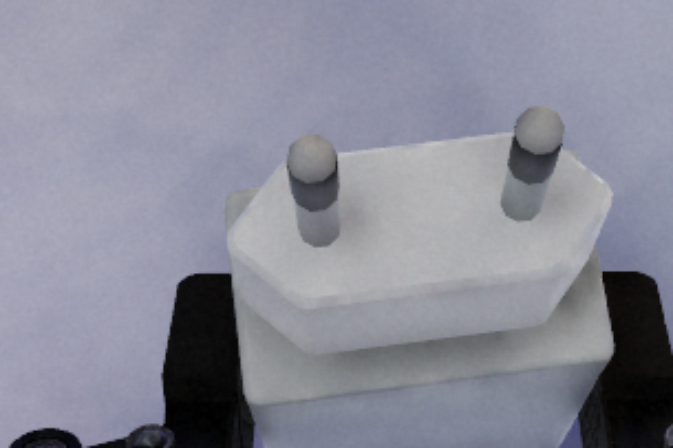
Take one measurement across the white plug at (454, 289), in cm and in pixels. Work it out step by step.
Physical size ≈ 3.7 cm
Edges: (236, 317), (599, 272)
Apparent size = √((599 - 236)² + (317 - 272)²) = 366 px
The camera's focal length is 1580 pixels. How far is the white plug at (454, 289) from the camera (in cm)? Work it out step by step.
Distance from the camera = focal length · physical size / apparent size = 1580 · 3.7 / 366 = 16.0 cm
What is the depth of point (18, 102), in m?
0.23
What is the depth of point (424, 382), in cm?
15.5
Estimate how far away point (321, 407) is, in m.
0.16
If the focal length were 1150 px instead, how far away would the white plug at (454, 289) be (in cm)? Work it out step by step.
Distance from the camera = focal length · physical size / apparent size = 1150 · 3.7 / 366 = 11.6 cm
